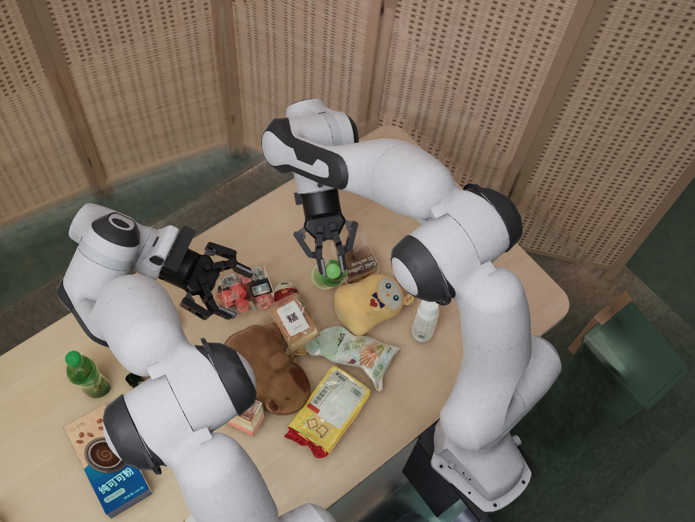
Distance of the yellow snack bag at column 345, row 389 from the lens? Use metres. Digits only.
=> 1.70
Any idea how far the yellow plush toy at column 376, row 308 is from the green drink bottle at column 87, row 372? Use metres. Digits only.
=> 0.63
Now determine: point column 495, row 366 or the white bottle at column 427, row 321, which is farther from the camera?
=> white bottle at column 427, row 321
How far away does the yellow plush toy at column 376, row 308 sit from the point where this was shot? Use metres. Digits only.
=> 1.78
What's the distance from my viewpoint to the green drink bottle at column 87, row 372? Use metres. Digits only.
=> 1.58
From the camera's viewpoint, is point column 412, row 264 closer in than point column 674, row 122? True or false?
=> true
